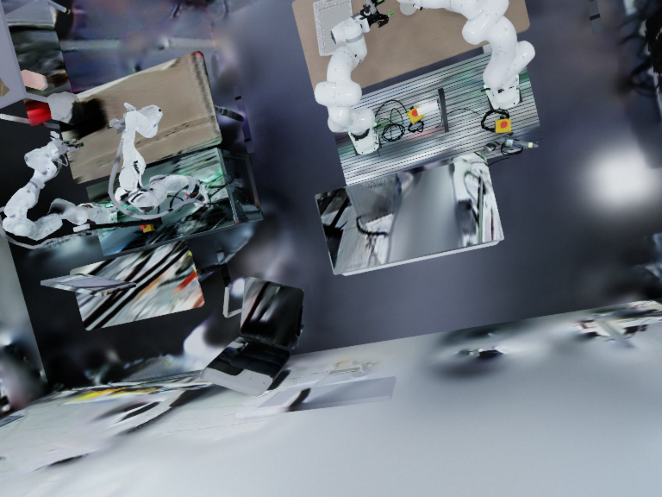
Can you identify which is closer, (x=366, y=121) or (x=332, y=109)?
(x=332, y=109)

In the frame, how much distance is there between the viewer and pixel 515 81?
7.559ft

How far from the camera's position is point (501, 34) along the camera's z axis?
182.5 cm

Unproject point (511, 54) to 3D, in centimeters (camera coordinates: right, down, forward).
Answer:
(81.5, -87.3, 192.9)

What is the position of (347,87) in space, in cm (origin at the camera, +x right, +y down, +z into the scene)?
(7.7, -73.2, 194.7)

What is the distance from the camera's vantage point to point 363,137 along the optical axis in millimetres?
2522

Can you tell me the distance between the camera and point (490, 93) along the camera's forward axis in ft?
7.941

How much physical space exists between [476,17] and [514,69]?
0.373m

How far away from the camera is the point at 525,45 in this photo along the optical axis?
2015 millimetres

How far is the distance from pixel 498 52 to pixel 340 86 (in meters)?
0.721

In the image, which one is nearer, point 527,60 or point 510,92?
point 527,60

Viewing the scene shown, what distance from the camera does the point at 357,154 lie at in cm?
266.9

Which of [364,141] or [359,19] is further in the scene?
[364,141]

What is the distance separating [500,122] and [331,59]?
1.047 metres

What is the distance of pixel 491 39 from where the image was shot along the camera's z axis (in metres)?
1.853

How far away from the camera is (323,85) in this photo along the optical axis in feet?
6.484

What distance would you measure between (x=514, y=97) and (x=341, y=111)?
1014 millimetres

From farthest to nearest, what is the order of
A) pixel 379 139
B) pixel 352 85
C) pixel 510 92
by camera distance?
pixel 379 139
pixel 510 92
pixel 352 85

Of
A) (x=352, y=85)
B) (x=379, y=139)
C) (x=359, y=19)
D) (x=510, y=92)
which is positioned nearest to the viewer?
(x=352, y=85)

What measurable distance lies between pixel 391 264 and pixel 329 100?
1.133 meters

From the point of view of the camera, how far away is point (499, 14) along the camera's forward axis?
1.807 m

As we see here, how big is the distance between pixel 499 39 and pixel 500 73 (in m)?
0.222

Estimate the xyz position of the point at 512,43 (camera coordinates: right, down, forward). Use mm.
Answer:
(791, -893, 1864)
